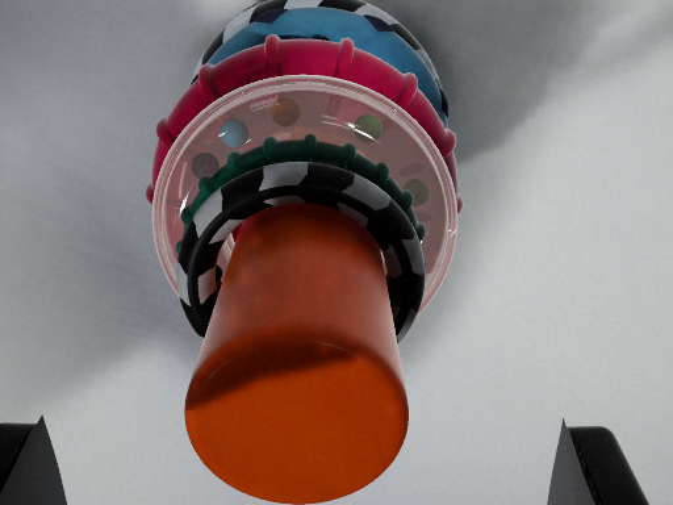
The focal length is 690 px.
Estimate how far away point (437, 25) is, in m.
0.276
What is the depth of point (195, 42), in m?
0.279
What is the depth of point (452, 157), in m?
0.204
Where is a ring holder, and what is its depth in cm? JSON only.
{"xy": [271, 347], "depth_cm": 11.5}
